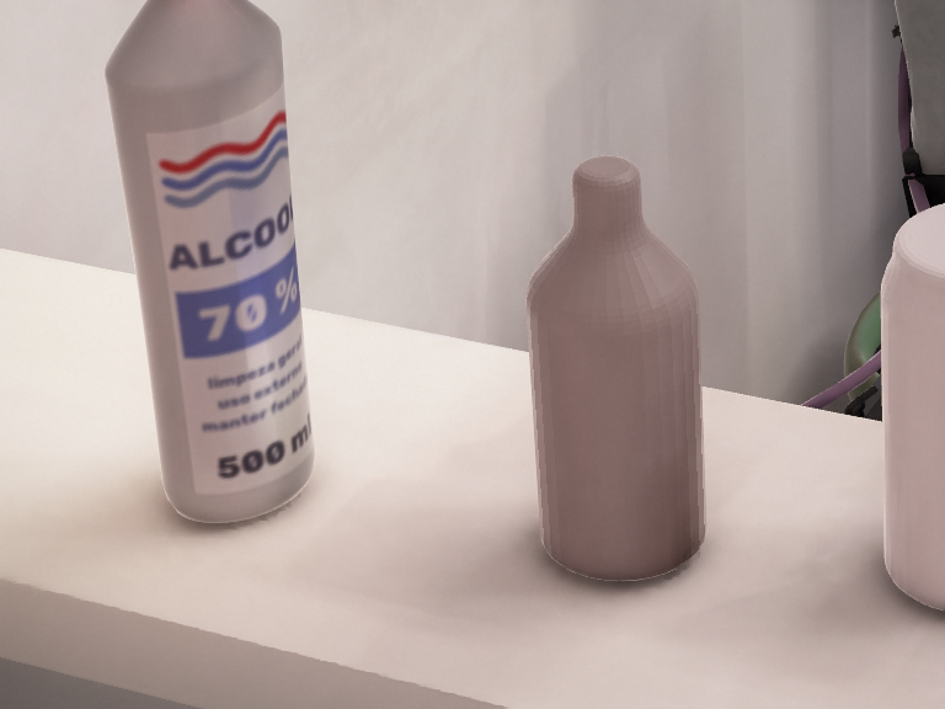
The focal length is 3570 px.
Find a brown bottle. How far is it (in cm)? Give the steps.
Location: (599, 366)
Endpoints: (532, 405), (702, 399)
Apparent size = √((702 − 532)² + (405 − 399)²) = 170 px
Physical size ≈ 6.7 cm
Depth = focal length × physical size ÷ apparent size = 3570 × 6.7 ÷ 170 = 140.7 cm
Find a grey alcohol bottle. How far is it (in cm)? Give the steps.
Location: (244, 337)
Endpoints: (134, 265), (296, 252)
Apparent size = √((296 − 134)² + (265 − 252)²) = 163 px
Physical size ≈ 6.8 cm
Depth = focal length × physical size ÷ apparent size = 3570 × 6.8 ÷ 163 = 148.9 cm
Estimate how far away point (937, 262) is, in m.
1.33
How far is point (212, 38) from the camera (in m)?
1.39
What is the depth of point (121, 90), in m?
1.39
